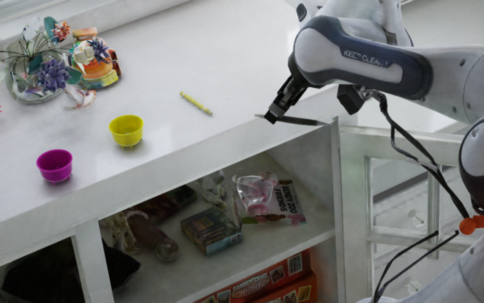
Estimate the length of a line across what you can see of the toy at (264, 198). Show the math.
Actual span ≈ 14.5 cm
Edge pixels: (231, 202), (297, 196)
Span in the image = √((297 − 231)² + (202 − 196)²) = 66 px
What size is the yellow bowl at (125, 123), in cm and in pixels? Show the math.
Actual span ≈ 5.5 cm
Edge pixels: (110, 131), (143, 131)
Span in the image = 143 − 110 = 33 px
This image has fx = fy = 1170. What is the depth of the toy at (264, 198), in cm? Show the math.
Depth = focal length × actual span ÷ span in the image = 1170 × 14.5 ÷ 66 = 257.0 cm
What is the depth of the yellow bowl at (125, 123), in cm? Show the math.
Depth = focal length × actual span ÷ span in the image = 1170 × 5.5 ÷ 33 = 195.0 cm
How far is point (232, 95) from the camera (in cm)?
209.2
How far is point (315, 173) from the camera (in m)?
2.415
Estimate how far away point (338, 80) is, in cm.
165.0
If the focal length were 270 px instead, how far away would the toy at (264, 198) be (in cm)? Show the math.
Depth = focal length × actual span ÷ span in the image = 270 × 14.5 ÷ 66 = 59.3 cm
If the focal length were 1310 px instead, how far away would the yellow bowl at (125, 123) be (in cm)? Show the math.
Depth = focal length × actual span ÷ span in the image = 1310 × 5.5 ÷ 33 = 218.3 cm
